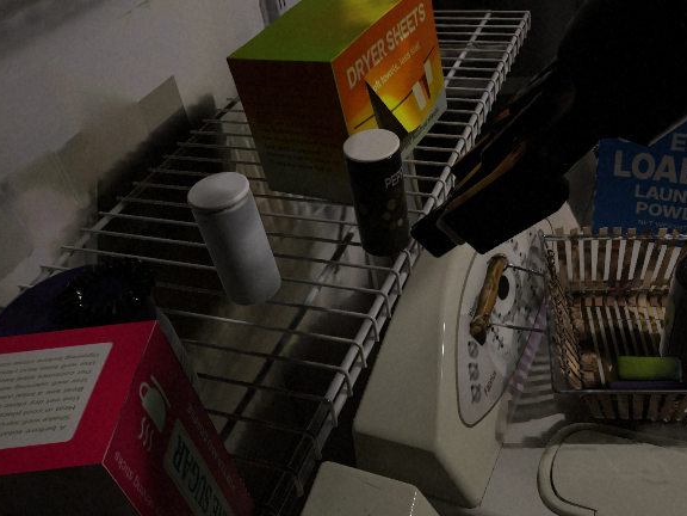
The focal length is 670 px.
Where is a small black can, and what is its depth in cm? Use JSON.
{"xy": [383, 216], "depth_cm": 49.4}
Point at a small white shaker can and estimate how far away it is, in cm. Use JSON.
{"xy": [231, 209], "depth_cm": 44.3}
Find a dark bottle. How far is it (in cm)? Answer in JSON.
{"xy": [682, 321], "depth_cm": 74.5}
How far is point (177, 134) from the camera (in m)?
0.747
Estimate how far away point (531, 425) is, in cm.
75.6
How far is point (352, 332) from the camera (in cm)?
132.3
